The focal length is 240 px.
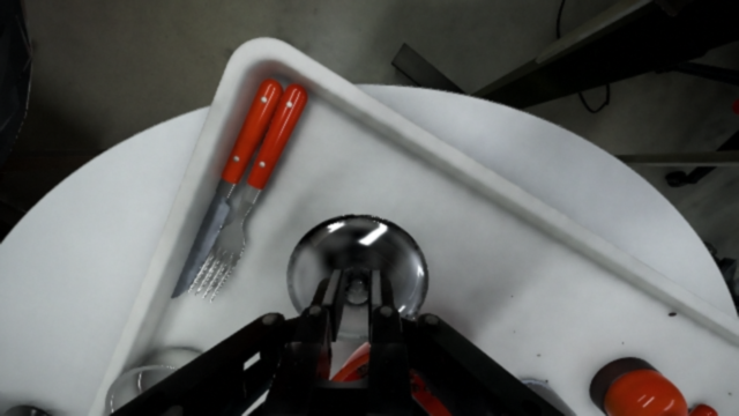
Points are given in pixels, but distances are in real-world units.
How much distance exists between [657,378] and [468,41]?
0.955m

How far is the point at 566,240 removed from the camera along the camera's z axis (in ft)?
0.684

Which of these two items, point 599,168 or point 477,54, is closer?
point 599,168

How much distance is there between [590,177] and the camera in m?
0.215

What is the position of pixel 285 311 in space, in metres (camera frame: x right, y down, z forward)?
(-0.080, 0.098, 0.229)

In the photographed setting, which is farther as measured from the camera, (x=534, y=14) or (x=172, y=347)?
(x=534, y=14)

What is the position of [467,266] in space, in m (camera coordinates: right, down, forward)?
(0.091, 0.054, 0.224)

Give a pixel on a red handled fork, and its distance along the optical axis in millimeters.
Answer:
[260,171], 189 millimeters

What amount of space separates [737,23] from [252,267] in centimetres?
52.4

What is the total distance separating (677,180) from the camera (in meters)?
0.910

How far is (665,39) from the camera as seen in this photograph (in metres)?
0.280

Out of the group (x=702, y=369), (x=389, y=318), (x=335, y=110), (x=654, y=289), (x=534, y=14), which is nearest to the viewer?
(x=389, y=318)

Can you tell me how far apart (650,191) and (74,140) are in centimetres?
149.5

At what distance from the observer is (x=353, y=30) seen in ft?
2.676

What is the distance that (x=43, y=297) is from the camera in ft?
0.737

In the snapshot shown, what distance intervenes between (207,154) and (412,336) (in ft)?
0.579

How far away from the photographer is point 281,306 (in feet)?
0.747

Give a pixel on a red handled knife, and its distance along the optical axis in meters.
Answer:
(214,221), 0.203 meters

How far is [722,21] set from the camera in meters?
0.241
